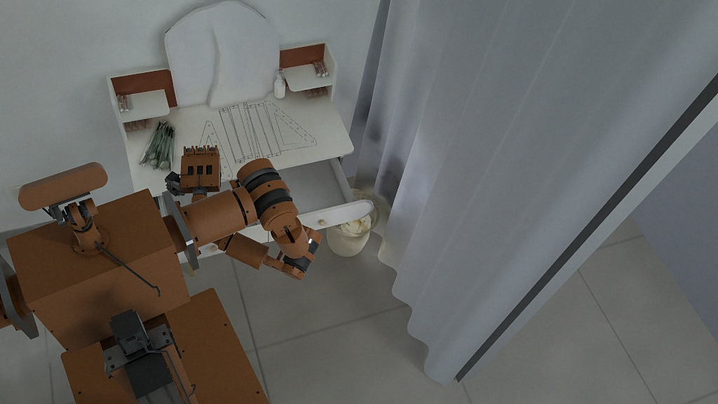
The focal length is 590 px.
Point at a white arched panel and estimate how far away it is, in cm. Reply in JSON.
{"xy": [200, 41], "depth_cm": 202.5}
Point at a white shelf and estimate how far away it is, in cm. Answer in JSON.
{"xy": [308, 76], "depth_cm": 227.9}
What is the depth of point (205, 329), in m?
2.223
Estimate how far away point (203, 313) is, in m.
2.255
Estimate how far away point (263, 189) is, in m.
1.396
